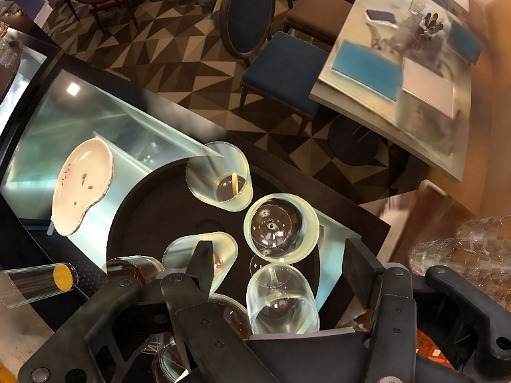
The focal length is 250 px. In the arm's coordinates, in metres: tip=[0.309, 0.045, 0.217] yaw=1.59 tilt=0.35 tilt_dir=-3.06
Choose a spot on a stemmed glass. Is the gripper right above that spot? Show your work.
Stemmed glass: at (281, 220)
Where the gripper would land: (270, 239)
Error right in the picture ≈ 0.012 m
Error up in the picture ≈ 0.021 m
Picture right, in the arm's axes = (cos(yaw), sin(yaw)) = (cos(1.59), sin(1.59)) = (-0.019, 1.000)
Picture up, in the arm's axes = (-sin(yaw), cos(yaw)) = (-1.000, -0.019)
Move = error right · picture right + error up · picture up = 0.012 · (-0.019, 1.000) + 0.021 · (-1.000, -0.019) = (-0.021, 0.012) m
Goal = tip + move = (0.309, 0.045) + (-0.021, 0.012) = (0.288, 0.057) m
Distance to move = √((-0.021)² + 0.012²) = 0.024 m
Lined up (within 0.02 m)? 0.024 ≥ 0.02, so no
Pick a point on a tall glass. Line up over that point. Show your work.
Tall glass: at (217, 166)
Where the gripper would land: (270, 239)
Error right in the picture ≈ -0.064 m
Error up in the picture ≈ 0.088 m
Picture right, in the arm's axes = (cos(yaw), sin(yaw)) = (cos(1.59), sin(1.59)) = (-0.019, 1.000)
Picture up, in the arm's axes = (-sin(yaw), cos(yaw)) = (-1.000, -0.019)
Move = error right · picture right + error up · picture up = -0.064 · (-0.019, 1.000) + 0.088 · (-1.000, -0.019) = (-0.087, -0.066) m
Goal = tip + move = (0.309, 0.045) + (-0.087, -0.066) = (0.222, -0.021) m
Distance to move = √((-0.087)² + (-0.066)²) = 0.109 m
Already lined up (within 0.02 m)? 0.109 ≥ 0.02, so no
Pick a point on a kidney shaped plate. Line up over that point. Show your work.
Kidney shaped plate: at (72, 187)
Where the gripper would land: (270, 239)
Error right in the picture ≈ -0.371 m
Error up in the picture ≈ 0.076 m
Picture right, in the arm's axes = (cos(yaw), sin(yaw)) = (cos(1.59), sin(1.59)) = (-0.019, 1.000)
Picture up, in the arm's axes = (-sin(yaw), cos(yaw)) = (-1.000, -0.019)
Move = error right · picture right + error up · picture up = -0.371 · (-0.019, 1.000) + 0.076 · (-1.000, -0.019) = (-0.069, -0.372) m
Goal = tip + move = (0.309, 0.045) + (-0.069, -0.372) = (0.240, -0.327) m
Distance to move = √((-0.069)² + (-0.372)²) = 0.378 m
Already lined up (within 0.02 m)? 0.378 ≥ 0.02, so no
